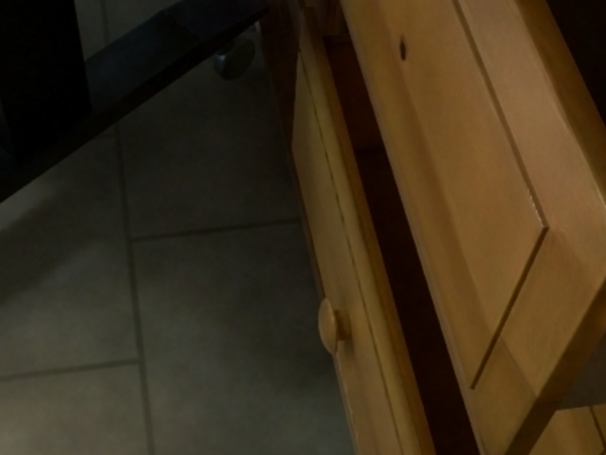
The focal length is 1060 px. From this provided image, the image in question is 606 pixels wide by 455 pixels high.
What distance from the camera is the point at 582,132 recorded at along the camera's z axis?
0.306 metres

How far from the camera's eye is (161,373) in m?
1.098

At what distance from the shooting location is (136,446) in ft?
3.449

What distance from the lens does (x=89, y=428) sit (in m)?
1.058

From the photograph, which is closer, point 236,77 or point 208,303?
point 208,303

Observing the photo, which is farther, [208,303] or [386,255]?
[208,303]

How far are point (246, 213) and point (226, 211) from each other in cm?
2.4

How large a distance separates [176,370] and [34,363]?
14.8 centimetres

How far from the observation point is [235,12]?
4.015ft

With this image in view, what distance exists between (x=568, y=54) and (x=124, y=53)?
900 mm

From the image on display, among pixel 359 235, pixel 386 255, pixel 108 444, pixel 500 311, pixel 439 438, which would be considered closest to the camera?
pixel 500 311

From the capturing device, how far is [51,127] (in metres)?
1.080

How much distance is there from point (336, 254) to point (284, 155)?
1.379 feet

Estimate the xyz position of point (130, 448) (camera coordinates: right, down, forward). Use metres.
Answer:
(-0.171, 0.220, 1.049)

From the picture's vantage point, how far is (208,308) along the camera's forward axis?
1.145 m

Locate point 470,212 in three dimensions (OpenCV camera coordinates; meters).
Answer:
(0.059, -0.005, 0.378)

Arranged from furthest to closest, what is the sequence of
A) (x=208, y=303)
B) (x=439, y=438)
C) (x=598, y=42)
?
1. (x=208, y=303)
2. (x=439, y=438)
3. (x=598, y=42)

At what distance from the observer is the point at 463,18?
1.201ft

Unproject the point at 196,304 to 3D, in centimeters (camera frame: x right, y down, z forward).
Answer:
(-11.5, 8.3, 114.7)

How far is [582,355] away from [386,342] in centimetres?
41.5

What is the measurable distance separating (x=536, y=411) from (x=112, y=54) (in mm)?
889

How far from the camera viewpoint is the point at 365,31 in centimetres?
49.1

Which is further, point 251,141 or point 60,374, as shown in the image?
point 251,141
